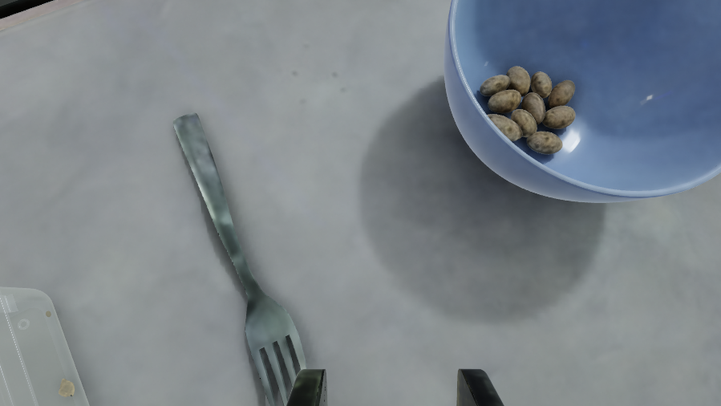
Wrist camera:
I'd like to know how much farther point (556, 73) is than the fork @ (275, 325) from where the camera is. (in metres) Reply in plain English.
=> Estimated 0.037 metres.
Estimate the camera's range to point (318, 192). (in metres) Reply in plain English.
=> Its depth is about 0.216 metres.
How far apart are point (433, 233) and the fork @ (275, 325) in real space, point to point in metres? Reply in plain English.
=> approx 0.106 metres
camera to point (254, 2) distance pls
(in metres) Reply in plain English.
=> Around 0.248 metres.
